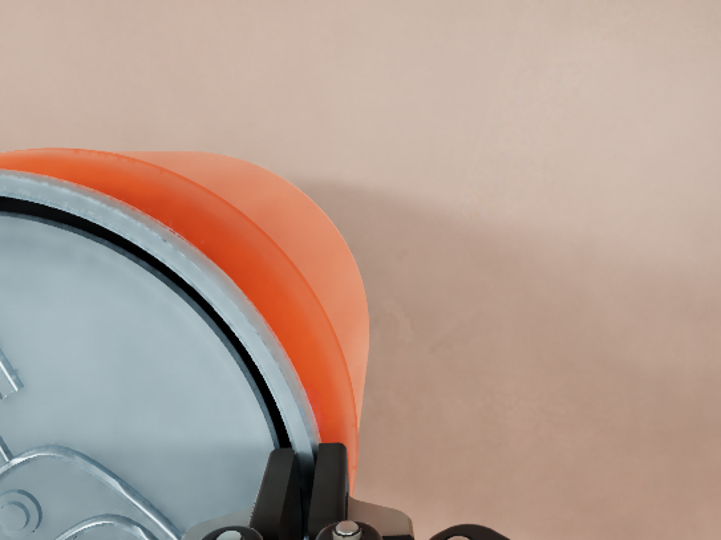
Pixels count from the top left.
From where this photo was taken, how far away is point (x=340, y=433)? roughly 18.6 cm
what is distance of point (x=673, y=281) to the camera roughly 42.5 cm
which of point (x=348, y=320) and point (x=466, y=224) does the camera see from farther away point (x=466, y=224)
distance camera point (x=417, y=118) roughly 40.5 cm
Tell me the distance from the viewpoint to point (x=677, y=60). roughly 40.2 cm
